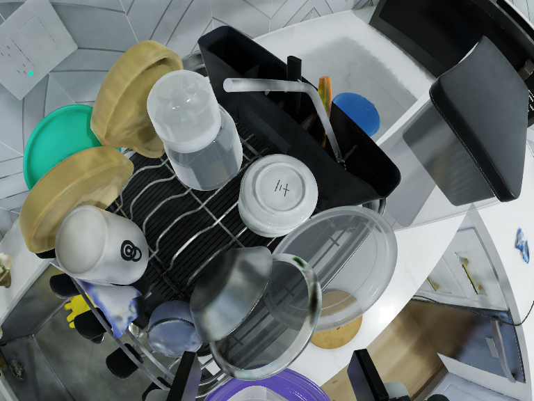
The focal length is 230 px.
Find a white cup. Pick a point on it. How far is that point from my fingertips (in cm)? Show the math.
Where the fingertips would meet: pixel (276, 349), depth ≈ 11.7 cm
White cup: pixel (273, 191), depth ≈ 21.7 cm
Forward = object depth - fingertip depth = 21.7 - 11.7 = 10.0 cm
Right of the fingertips ≈ 0.1 cm
Down from the fingertips ≈ -9.6 cm
Total distance = √(forward² + right² + down²) = √(10.0² + 0.1² + (-9.6)²) = 13.9 cm
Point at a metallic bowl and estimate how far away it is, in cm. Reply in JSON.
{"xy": [222, 291], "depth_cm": 18.9}
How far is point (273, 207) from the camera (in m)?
0.214
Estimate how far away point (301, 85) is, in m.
0.113
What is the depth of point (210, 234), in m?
0.341
